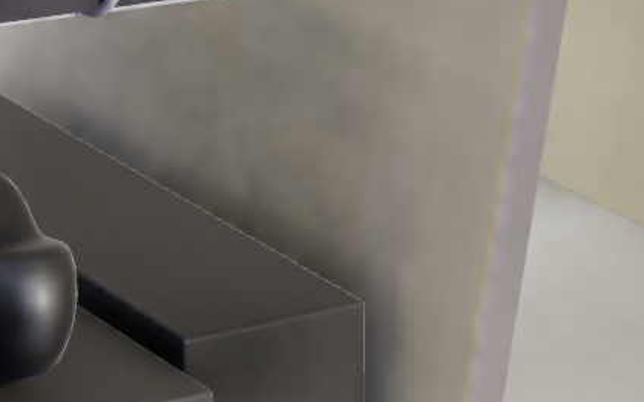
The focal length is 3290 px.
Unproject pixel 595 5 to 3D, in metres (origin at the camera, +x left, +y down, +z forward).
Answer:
(-0.122, -0.087, 1.483)

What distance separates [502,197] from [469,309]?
1.66 inches

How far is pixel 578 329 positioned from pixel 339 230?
245mm

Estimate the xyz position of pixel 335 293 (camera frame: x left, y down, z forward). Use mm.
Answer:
(-4, 31, 1105)

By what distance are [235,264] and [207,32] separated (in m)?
0.107

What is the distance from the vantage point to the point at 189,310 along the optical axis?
1.075 metres

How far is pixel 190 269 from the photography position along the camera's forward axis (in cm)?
110.9

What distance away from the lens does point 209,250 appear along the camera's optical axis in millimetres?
1126

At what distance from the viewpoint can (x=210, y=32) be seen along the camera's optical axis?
118.4 centimetres

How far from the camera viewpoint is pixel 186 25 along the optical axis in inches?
47.01

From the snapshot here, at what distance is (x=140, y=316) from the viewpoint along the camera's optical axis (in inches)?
42.10

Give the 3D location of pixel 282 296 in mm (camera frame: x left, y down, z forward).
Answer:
(13, 32, 1097)

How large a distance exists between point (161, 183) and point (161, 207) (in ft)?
0.201

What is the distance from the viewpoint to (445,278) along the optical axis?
43.59 inches

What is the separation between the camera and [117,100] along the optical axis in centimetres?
123.2

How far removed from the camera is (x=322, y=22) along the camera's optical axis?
113.6 cm
